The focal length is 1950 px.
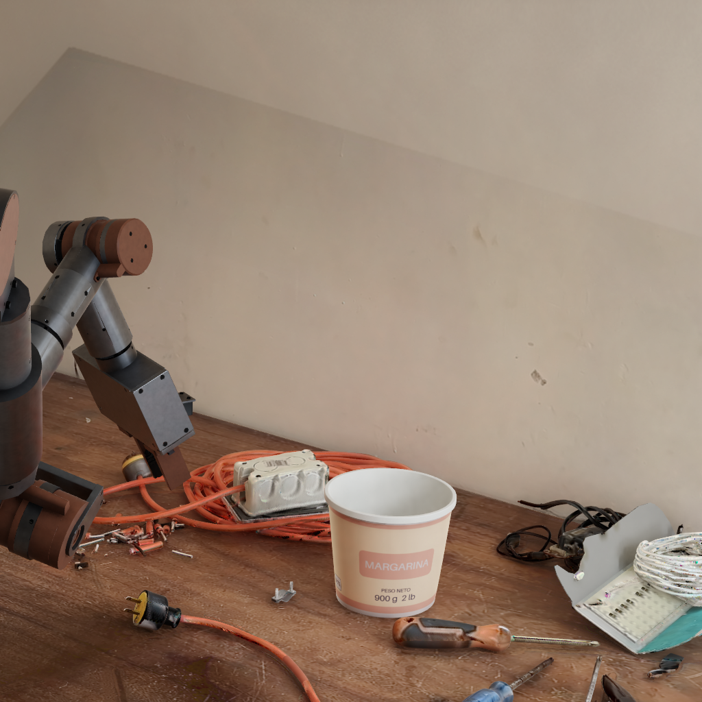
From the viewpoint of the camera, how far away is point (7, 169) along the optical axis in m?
2.682

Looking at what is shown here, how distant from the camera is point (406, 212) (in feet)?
7.604

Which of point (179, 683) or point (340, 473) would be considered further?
point (340, 473)

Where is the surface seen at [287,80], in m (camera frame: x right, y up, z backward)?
(-0.077, 0.329, -2.374)

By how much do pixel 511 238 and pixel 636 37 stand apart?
28.2cm

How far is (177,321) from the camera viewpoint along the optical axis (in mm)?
2557

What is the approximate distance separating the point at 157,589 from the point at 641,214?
664 mm

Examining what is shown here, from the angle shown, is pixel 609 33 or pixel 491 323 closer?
pixel 609 33

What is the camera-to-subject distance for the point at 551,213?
220.5 centimetres

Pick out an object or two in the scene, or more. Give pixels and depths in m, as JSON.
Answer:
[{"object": "cream margarine tub", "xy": [409, 512], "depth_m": 2.068}, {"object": "blue handled screwdriver", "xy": [498, 688], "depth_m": 1.808}, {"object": "white wire coil", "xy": [669, 546], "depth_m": 2.075}]

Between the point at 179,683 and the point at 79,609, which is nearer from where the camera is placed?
the point at 179,683

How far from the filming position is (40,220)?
104.97 inches

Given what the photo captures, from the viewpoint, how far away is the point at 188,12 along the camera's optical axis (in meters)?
2.438

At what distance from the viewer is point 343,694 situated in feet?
6.015

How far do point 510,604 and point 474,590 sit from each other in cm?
4.7

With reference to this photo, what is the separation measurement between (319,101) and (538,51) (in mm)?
310

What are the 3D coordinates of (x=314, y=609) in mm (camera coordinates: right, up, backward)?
(-38, -266, -2006)

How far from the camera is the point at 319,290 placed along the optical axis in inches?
95.19
